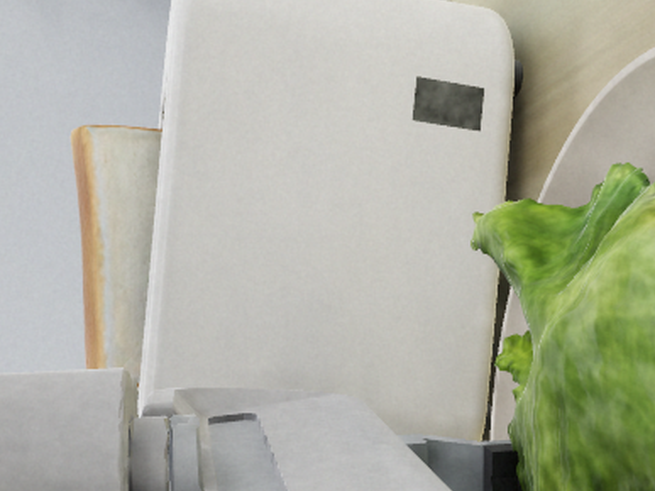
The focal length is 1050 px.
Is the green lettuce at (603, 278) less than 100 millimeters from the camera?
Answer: No.
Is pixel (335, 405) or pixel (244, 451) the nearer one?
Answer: Pixel (244, 451).
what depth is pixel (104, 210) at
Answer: 452 millimeters.
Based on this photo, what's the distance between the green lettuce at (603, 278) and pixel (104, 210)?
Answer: 256 millimeters.
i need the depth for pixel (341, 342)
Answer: 440 millimeters.
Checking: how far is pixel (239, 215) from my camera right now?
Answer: 436 millimeters.
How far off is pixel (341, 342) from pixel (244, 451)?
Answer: 144 millimeters.
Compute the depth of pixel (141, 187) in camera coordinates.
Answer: 460 millimeters.
